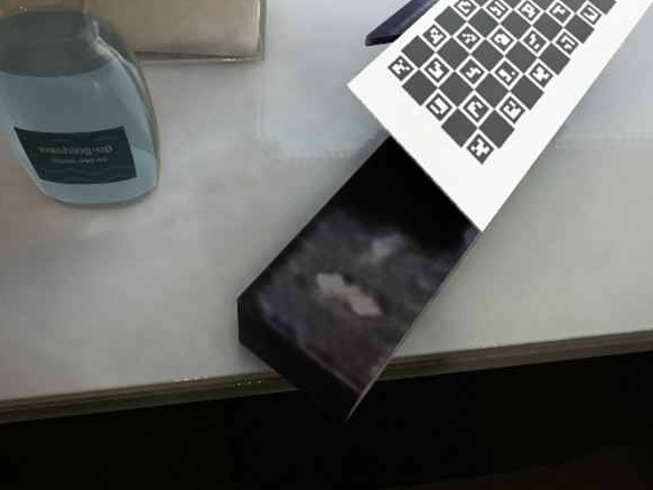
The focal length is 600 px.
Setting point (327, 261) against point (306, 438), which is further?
point (306, 438)

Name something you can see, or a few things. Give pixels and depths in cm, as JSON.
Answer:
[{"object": "dish soap bottle", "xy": [62, 62], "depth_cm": 29.9}, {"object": "black box", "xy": [336, 339], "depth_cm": 31.9}, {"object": "checkerboard board", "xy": [516, 42], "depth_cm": 43.1}]

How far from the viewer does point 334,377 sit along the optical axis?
313mm

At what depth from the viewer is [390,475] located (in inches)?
36.24

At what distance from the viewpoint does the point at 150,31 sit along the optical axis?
47.6cm

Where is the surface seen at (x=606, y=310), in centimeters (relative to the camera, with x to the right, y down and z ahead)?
(19.5, 4.5, 42.4)

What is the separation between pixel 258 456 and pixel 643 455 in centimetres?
98.1

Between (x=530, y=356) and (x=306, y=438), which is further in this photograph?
(x=306, y=438)

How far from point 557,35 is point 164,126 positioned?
0.300 m

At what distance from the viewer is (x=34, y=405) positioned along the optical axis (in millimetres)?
361

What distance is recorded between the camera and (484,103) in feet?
1.299

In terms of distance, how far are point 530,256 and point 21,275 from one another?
0.349 m

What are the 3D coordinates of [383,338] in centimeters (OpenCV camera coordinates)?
(3.0, 5.0, 32.2)

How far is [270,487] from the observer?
0.843 meters

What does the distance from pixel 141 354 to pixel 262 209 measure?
13.2 centimetres

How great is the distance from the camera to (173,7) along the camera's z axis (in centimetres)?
45.7

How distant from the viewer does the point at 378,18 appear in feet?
1.799

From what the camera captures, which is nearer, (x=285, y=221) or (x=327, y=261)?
(x=327, y=261)
